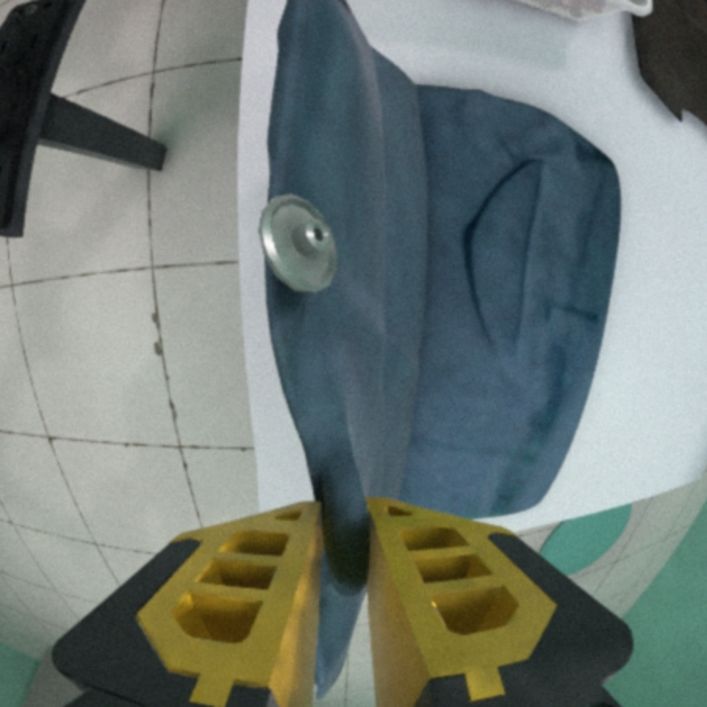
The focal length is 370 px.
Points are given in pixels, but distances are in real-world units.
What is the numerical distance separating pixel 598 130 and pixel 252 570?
1.150ft

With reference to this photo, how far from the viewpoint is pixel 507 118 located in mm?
202

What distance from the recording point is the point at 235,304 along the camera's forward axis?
0.554m

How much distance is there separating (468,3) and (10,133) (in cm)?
35.6

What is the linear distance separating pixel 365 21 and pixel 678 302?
1.264ft

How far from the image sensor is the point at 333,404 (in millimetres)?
85

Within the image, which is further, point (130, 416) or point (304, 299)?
point (130, 416)

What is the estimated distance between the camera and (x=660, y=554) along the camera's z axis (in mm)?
1069

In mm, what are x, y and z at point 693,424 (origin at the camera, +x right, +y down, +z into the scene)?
(462, 97, 347)

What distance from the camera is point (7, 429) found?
0.575 meters

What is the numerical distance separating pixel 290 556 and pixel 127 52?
2.363 ft

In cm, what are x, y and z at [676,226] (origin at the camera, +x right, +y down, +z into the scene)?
(32.0, -12.4, 25.3)

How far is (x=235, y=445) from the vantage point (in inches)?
25.06

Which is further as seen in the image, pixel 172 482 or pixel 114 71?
pixel 172 482

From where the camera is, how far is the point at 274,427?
10.77 inches

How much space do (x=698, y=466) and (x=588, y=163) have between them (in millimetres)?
515

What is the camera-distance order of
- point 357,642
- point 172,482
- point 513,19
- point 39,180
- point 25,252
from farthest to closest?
point 357,642 → point 172,482 → point 25,252 → point 39,180 → point 513,19

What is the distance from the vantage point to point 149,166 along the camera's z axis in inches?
16.64

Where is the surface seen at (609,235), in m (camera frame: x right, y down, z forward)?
(0.201, -0.091, 0.232)

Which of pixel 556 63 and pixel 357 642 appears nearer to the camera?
pixel 556 63

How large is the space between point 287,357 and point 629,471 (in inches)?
18.38

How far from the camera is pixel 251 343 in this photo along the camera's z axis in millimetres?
250

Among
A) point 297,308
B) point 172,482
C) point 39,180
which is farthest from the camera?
point 172,482
